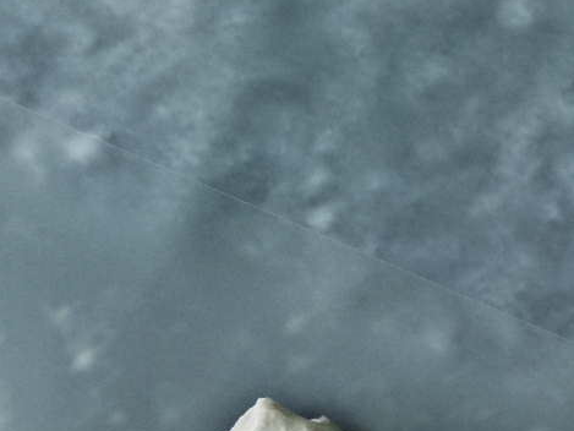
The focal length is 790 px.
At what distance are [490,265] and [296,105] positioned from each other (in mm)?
45

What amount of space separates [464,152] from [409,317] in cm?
3.1

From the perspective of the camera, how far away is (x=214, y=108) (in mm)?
143

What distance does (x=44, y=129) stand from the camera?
14.4cm

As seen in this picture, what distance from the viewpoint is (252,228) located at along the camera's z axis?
14.3 centimetres

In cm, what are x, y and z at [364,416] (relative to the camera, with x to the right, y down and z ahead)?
(1.4, 3.7, 14.3)

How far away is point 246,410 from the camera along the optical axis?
0.143 meters

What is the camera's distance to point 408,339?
14.3 centimetres

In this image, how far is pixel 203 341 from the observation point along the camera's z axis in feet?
0.469

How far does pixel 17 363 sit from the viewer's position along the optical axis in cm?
14.4

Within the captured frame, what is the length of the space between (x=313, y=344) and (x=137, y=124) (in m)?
0.051

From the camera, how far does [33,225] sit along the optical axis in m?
0.144

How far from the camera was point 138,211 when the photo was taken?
0.143 meters

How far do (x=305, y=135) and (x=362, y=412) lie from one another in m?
0.052

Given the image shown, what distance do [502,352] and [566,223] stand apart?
26 mm

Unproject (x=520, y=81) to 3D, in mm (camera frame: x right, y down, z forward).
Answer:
(42, -24, 142)

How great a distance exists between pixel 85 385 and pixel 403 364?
0.192 feet

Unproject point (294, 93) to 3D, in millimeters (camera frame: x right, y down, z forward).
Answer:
(1, -22, 143)
